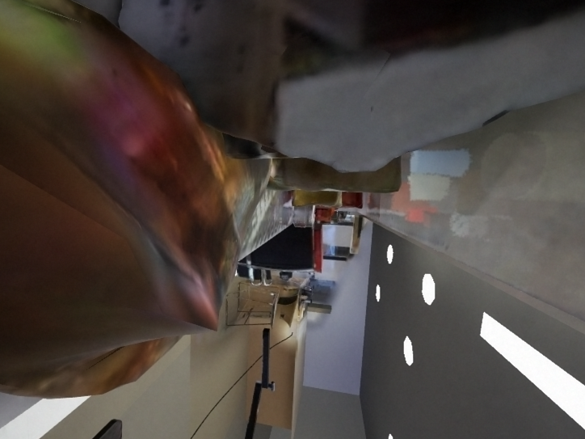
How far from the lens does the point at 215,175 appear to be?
83mm

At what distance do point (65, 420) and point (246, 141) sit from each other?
2.233 meters

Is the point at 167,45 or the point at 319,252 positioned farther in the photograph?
the point at 319,252

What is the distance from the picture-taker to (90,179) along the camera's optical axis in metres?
0.030

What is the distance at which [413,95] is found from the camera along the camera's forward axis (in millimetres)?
52

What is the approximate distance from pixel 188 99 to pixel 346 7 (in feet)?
0.153

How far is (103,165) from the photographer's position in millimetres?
35

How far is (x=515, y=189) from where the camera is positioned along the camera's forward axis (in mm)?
168

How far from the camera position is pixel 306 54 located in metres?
0.059

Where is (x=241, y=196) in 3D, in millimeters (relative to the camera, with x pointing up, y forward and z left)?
(11, 116, 26)

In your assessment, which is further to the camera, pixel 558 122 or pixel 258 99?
pixel 558 122

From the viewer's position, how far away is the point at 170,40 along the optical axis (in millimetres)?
71

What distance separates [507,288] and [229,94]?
1758mm

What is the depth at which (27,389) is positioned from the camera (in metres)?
0.034

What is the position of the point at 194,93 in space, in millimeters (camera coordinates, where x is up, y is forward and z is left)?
(37, 68, 29)

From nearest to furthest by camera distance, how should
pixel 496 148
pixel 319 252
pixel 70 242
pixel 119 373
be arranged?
pixel 70 242 → pixel 119 373 → pixel 496 148 → pixel 319 252

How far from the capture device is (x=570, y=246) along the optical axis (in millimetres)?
128

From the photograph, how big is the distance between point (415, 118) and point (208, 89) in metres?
0.056

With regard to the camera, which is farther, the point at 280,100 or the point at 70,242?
the point at 280,100

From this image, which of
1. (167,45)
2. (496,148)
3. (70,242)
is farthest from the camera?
(496,148)

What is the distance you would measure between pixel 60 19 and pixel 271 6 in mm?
53

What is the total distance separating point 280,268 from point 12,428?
95.6 centimetres

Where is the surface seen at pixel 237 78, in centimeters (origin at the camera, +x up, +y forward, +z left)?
(3.9, 6.5, 1.5)
